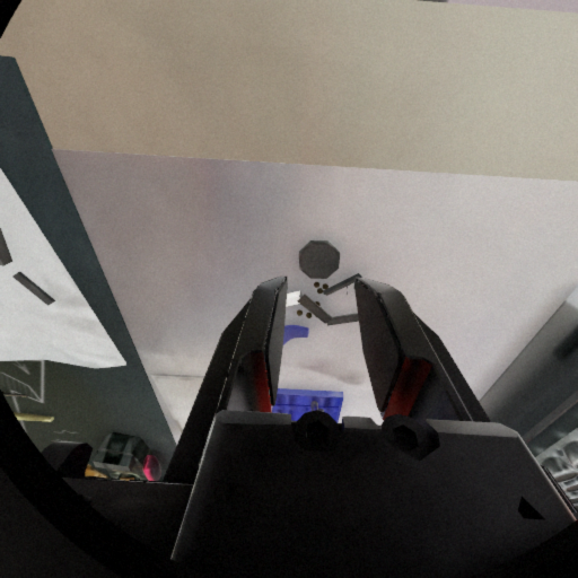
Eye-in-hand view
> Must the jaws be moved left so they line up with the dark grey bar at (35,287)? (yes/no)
Yes
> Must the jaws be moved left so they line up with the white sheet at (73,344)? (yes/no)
Yes
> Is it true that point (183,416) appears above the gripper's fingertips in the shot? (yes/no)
No
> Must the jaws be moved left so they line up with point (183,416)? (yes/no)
Yes
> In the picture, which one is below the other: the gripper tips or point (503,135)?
The gripper tips
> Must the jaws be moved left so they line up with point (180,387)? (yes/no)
Yes
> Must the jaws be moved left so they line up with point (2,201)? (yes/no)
Yes
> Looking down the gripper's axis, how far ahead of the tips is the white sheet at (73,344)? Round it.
0.02m
